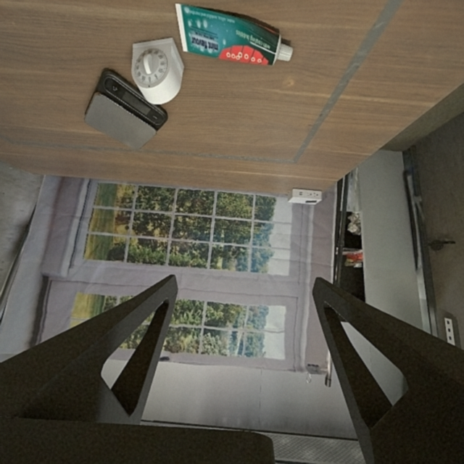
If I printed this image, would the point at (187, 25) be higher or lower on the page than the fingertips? higher
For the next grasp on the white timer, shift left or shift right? left
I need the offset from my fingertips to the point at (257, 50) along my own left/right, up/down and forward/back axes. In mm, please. 20 to the right, 215 up and 305 forward
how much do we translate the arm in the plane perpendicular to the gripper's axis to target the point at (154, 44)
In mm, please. 160 to the left and 235 up
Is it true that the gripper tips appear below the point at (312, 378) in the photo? no
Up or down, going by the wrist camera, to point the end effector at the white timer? up
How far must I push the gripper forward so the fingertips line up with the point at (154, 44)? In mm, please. 334
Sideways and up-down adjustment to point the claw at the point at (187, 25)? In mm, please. 94 to the left and 250 up
